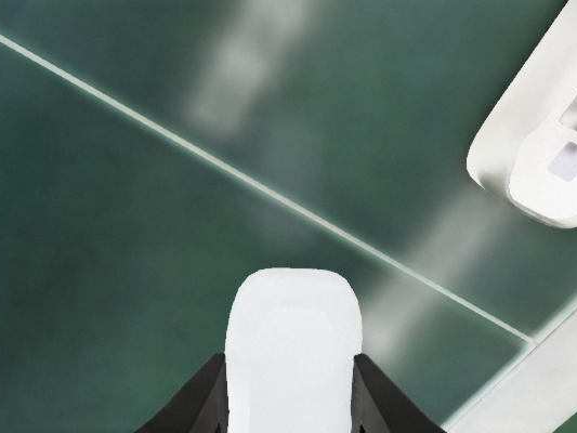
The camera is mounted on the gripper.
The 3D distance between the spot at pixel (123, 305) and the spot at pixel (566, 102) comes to 16 cm.
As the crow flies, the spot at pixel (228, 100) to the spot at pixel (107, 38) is 4 cm.
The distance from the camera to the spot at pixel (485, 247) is 18 cm.
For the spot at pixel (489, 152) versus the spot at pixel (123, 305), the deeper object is the spot at pixel (123, 305).
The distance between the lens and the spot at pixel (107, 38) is 15 cm.
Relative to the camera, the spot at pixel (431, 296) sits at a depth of 19 cm.
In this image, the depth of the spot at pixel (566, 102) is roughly 14 cm.
